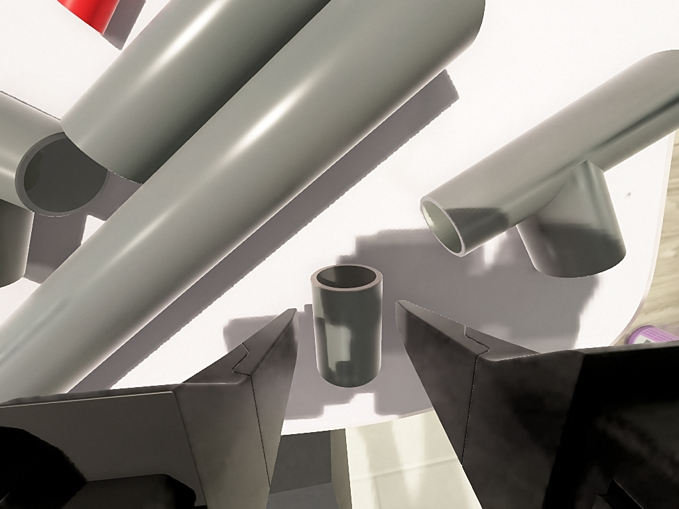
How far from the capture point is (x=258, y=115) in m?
0.065

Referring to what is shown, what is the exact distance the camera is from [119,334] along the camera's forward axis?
8.9cm

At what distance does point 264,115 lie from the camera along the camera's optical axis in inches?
2.57

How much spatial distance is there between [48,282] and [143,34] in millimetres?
85

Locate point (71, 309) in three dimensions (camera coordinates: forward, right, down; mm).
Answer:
(78, -88, 18)

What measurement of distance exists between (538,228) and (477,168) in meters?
0.037

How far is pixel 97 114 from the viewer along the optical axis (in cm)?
6.8

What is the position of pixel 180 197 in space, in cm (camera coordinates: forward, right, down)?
(7.0, -4.7, -1.7)

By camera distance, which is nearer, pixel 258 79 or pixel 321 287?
pixel 258 79

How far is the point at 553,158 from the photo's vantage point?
0.080 m

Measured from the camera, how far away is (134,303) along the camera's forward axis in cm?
8.2

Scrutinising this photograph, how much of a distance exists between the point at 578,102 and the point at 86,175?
0.192m

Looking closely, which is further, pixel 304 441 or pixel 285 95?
pixel 304 441

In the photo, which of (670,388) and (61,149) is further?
(61,149)

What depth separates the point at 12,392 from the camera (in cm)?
8.6

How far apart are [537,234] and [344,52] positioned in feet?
0.324

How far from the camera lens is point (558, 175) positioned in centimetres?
8.1
